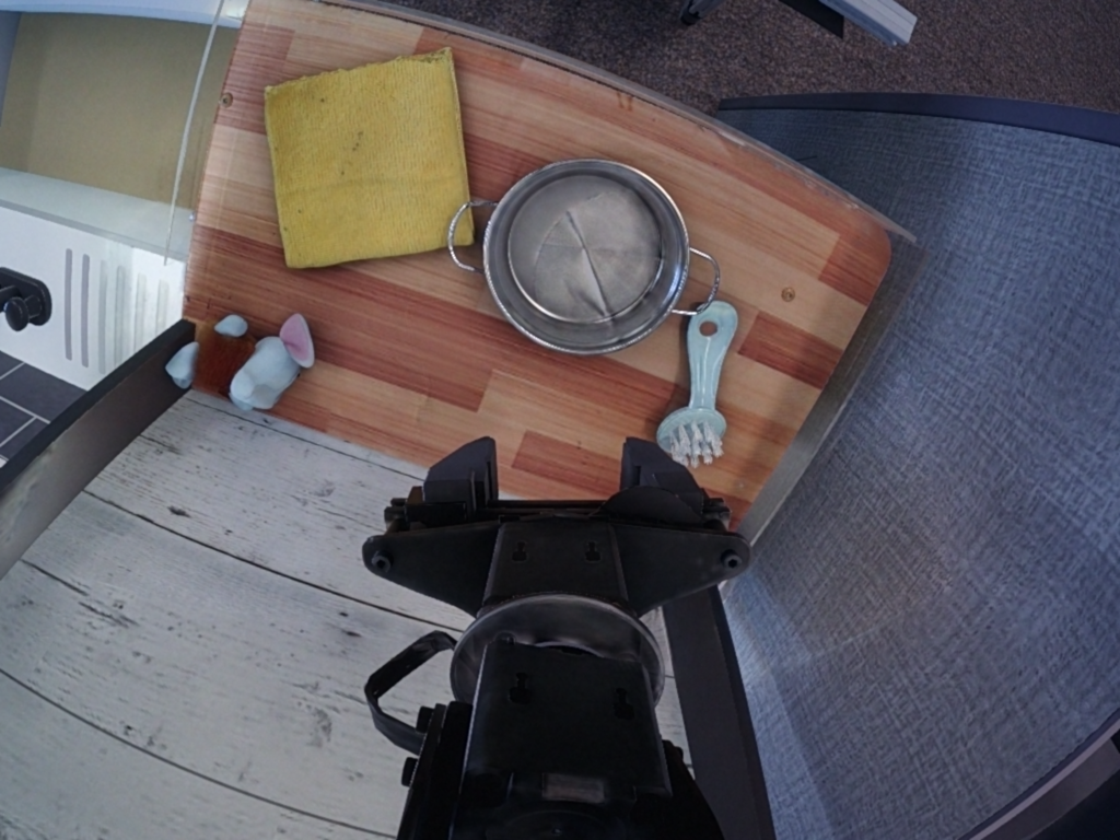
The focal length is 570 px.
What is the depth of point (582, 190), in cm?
26.9
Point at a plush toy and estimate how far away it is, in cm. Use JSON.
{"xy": [245, 373], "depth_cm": 28.1}
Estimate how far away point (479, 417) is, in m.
0.33
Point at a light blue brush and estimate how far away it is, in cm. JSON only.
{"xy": [695, 429], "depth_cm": 30.6}
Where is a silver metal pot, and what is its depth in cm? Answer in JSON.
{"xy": [629, 243], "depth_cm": 28.2}
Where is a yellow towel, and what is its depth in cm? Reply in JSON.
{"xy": [329, 158], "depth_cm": 24.7}
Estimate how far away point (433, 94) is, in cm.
23.5
